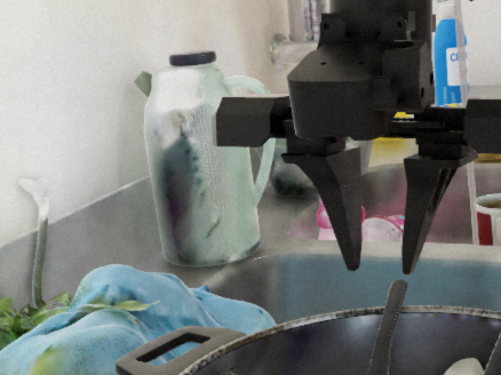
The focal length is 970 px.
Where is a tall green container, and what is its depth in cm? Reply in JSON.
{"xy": [214, 229], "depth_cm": 107.4}
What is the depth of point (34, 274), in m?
0.921
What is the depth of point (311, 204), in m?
1.318
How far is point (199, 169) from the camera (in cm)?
105.0
